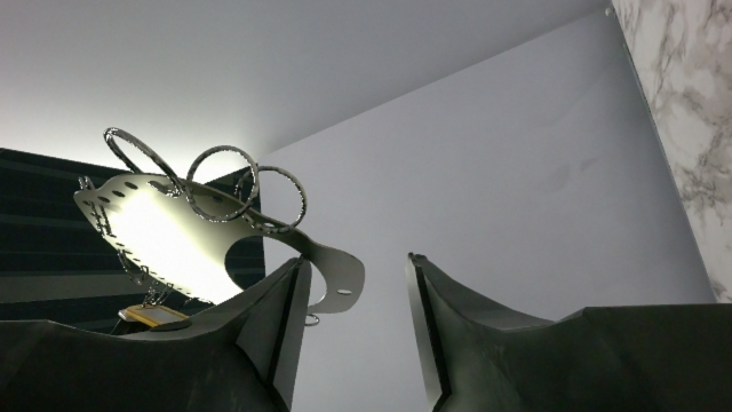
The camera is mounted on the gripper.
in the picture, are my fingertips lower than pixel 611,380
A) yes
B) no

B

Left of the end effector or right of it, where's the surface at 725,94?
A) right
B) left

A

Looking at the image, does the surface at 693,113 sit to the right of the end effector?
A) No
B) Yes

B

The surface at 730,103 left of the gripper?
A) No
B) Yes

A

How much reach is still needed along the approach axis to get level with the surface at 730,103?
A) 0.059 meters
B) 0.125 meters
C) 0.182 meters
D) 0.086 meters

C

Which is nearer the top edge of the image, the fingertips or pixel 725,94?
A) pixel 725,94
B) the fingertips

A

